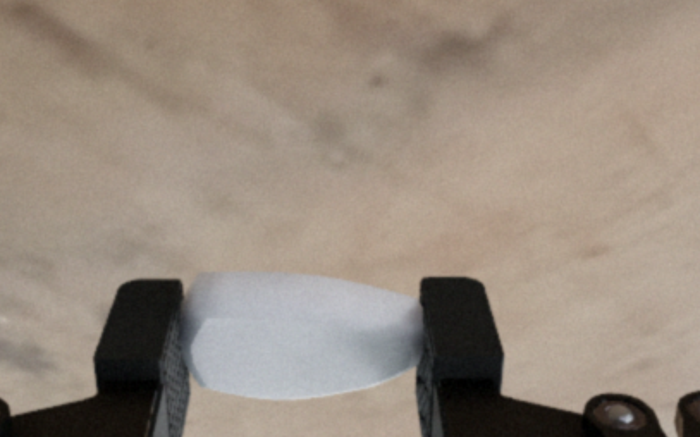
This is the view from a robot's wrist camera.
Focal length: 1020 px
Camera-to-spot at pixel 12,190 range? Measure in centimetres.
Roughly 20.7cm.

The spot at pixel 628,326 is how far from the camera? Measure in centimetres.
Roughly 23.4cm.

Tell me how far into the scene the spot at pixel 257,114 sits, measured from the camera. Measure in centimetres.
Roughly 18.9cm.

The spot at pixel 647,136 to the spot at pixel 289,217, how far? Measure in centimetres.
Roughly 7.2cm.

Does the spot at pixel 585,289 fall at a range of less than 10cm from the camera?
No.

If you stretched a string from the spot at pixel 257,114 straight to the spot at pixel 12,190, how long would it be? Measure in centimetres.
Roughly 5.6cm.

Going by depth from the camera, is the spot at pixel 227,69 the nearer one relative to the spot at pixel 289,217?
Yes.

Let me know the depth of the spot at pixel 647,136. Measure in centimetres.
Roughly 19.0cm.

